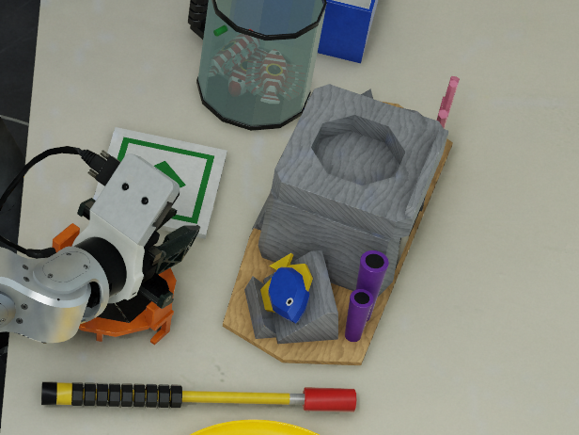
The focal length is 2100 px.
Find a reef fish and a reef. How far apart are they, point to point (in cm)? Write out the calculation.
Reef fish: pixel (280, 288), depth ≈ 176.7 cm
Reef: pixel (328, 165), depth ≈ 180.8 cm
Difference in the image plane ≈ 11.2 cm
Depth difference = 180.8 − 176.7 = 4.1 cm
Total distance = √(difference in the image plane² + depth difference²) = √(11.2² + 4.1²) = 11.9 cm
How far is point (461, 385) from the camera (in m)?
1.777
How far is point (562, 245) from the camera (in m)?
1.900
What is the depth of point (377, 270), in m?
1.742
